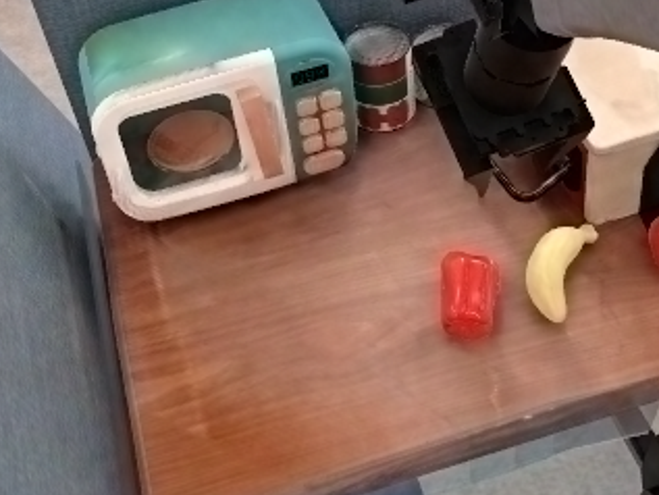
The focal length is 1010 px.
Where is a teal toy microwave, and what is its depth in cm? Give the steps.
Pixel: (186, 96)
Opposite edges: (93, 134), (351, 64)
Apparent size = √((351 - 93)² + (134 - 64)²) = 267 px
Physical size ≈ 21.7 cm
Depth = focal length × physical size / apparent size = 1010 × 21.7 / 267 = 82.1 cm
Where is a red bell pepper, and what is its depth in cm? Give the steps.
Pixel: (475, 290)
Opposite edges: (470, 253), (470, 340)
Apparent size = 340 - 253 = 87 px
Physical size ≈ 6.5 cm
Depth = focal length × physical size / apparent size = 1010 × 6.5 / 87 = 75.5 cm
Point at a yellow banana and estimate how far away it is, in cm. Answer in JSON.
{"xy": [560, 240], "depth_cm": 79.4}
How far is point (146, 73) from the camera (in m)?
0.816
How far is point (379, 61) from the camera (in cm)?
90.4
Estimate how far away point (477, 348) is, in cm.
76.4
